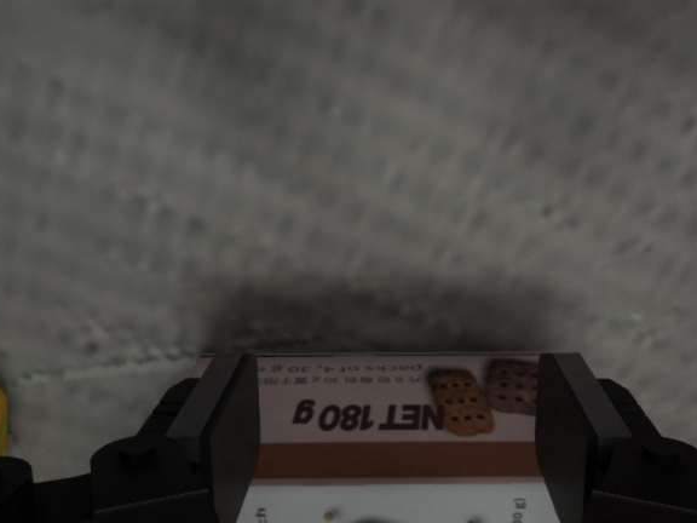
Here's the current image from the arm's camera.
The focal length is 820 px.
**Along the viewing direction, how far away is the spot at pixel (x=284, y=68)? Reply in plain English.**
That's 0.188 metres.

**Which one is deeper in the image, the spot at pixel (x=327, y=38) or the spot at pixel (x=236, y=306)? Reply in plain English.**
the spot at pixel (x=236, y=306)

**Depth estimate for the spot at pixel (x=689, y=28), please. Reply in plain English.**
Around 0.180 metres.

